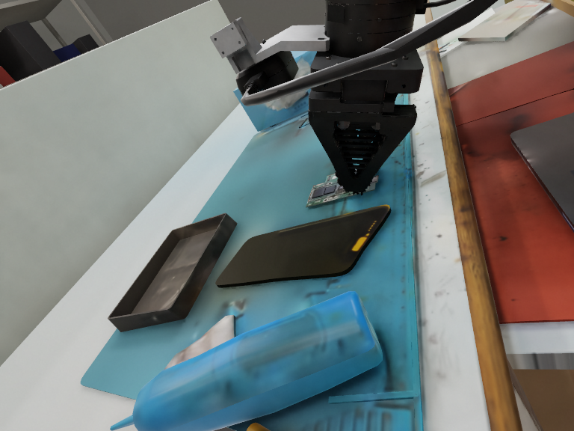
- Range to the flat white box near 505,29? (Unit: millimeters) Format: JSON
- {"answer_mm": 516}
- What depth would a depth sensor at the camera report for the blue cylinder near 190,401? (Unit: millimeters) Format: JSON
- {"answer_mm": 161}
- Which is farther away in this picture, the black phone screen near 259,254 or the spot at 249,224? Format: JSON
- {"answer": "spot at 249,224"}
- Quick sanity check: the dark tray near 190,251 more than 900 millimeters out from the camera? Format: JSON
- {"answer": false}
- Who is nearer to the camera, the spot at 537,189 or the spot at 390,124? Format: JSON
- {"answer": "spot at 390,124"}
- depth from camera for the spot at 177,361
(Unit: millimeters) Format: JSON
- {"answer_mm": 228}
